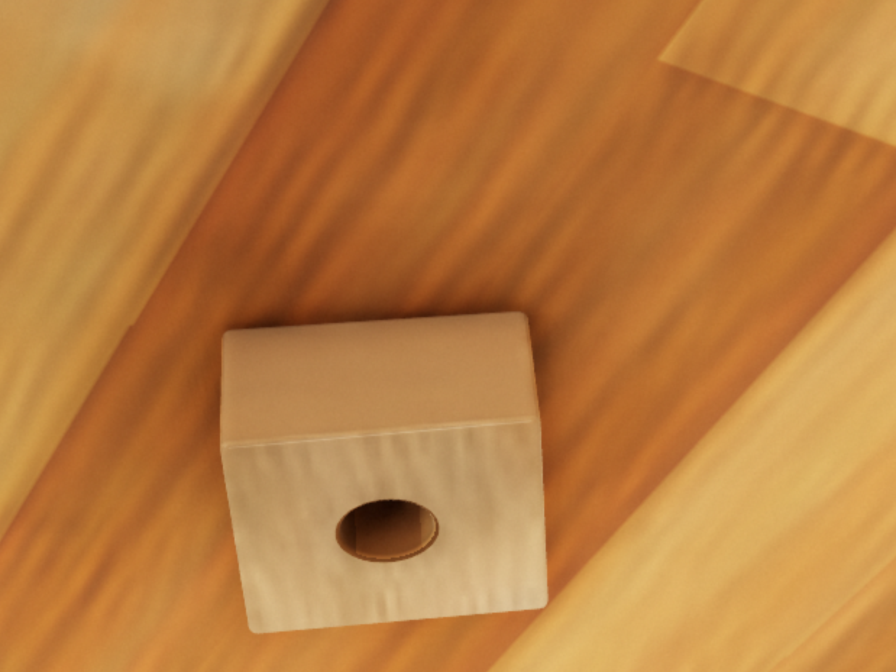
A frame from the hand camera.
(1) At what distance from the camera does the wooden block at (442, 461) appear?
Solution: Around 19 cm.
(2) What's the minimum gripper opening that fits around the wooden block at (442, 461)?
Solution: That'd be about 3 cm.
